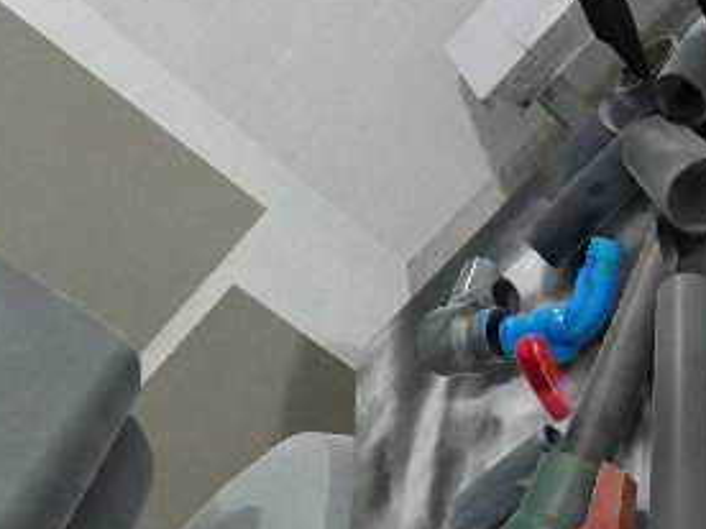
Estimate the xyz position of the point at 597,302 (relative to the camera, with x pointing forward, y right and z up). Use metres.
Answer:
(0.338, 0.125, -0.019)

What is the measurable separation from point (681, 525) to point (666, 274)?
13.5cm

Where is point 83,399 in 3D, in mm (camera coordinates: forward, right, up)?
(409, -144, -75)

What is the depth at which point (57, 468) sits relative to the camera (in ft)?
1.20

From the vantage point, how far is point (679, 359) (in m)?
0.25

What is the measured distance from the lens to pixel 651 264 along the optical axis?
313 mm

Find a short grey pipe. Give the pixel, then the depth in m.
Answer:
(704, 520), 0.206 m

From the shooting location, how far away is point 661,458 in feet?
0.75

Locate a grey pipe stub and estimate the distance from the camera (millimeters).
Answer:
(689, 195), 359 millimeters

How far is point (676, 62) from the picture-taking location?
13.38 inches

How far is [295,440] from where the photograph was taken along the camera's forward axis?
0.69 m

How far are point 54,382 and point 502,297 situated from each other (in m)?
0.27

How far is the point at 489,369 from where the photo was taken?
408 mm

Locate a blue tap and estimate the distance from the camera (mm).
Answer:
(469,346), 398 mm

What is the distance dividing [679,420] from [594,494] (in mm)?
42

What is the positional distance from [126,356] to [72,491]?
0.11 m

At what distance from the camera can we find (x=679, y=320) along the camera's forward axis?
26.7cm
